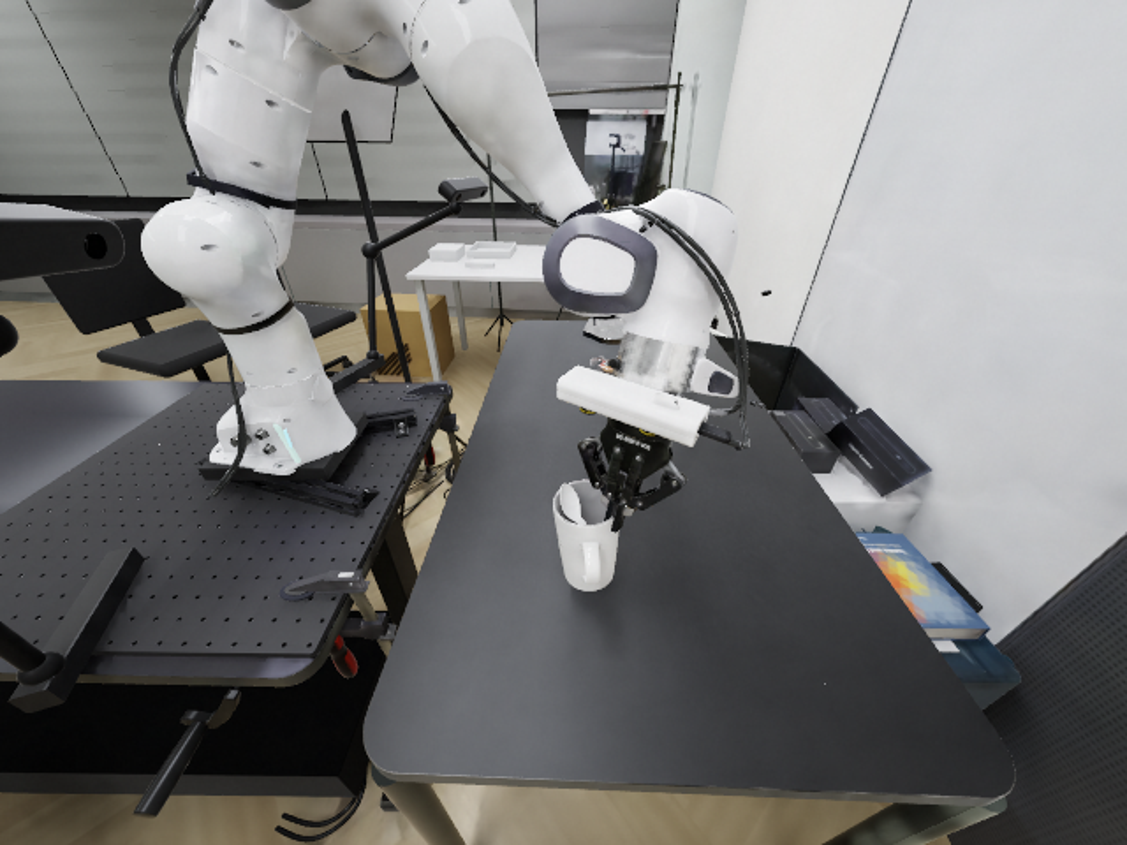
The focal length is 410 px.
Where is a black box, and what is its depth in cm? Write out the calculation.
Position in the image: (870, 448)
Edge pixels: (859, 471), (896, 435)
Size in the image = √((896 - 859)² + (471 - 435)²) = 52 px
Real size ≈ 12.6 cm
Distance from the camera = focal length · real size / size in the image = 410 · 12.6 / 52 = 99.3 cm
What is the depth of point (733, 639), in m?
0.522
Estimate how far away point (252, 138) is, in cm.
46.1
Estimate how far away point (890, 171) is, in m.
1.184
